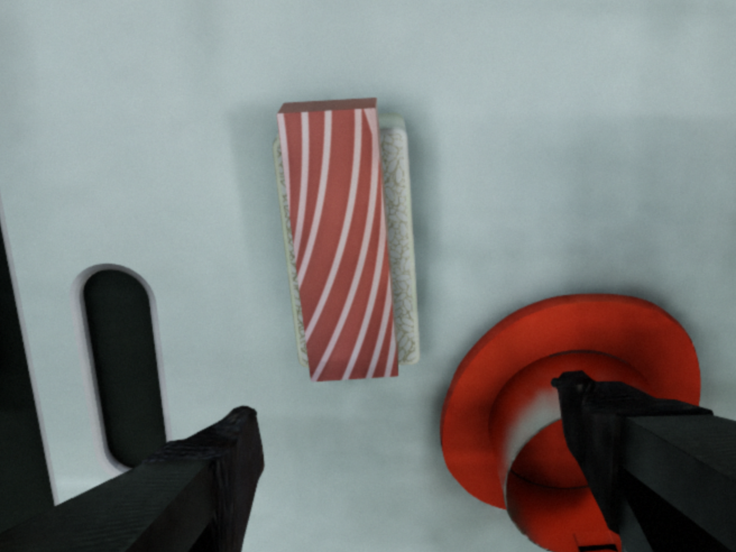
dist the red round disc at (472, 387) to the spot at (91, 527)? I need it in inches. 6.5 inches
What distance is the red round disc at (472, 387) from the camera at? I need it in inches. 9.5 inches
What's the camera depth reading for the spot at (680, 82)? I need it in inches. 8.4 inches
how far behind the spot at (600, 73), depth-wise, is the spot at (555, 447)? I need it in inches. 1.5 inches
